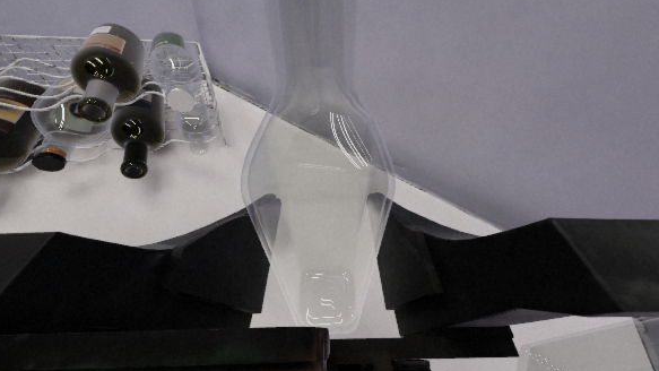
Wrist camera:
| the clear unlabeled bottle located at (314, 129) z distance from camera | 6.5 cm |
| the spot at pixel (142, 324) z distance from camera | 4.6 cm |
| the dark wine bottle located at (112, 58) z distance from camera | 31.0 cm |
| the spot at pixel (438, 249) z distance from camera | 6.4 cm |
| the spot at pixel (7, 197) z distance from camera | 32.9 cm |
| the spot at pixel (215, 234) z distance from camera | 6.9 cm |
